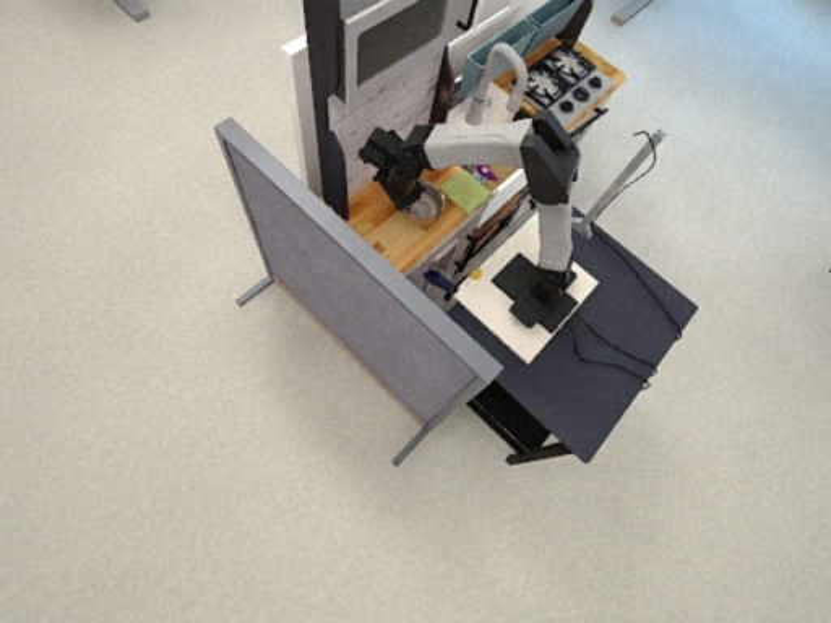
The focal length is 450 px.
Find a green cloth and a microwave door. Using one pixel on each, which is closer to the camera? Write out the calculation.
Green cloth: pixel (460, 185), depth ≈ 116.6 cm
Microwave door: pixel (408, 28), depth ≈ 75.6 cm
Comparison: 75.6 < 116.6
Closer to the camera: microwave door
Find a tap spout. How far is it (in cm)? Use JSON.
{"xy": [518, 90], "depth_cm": 106.2}
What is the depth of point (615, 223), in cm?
188.0
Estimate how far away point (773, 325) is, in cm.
179.0
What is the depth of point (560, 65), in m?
1.386
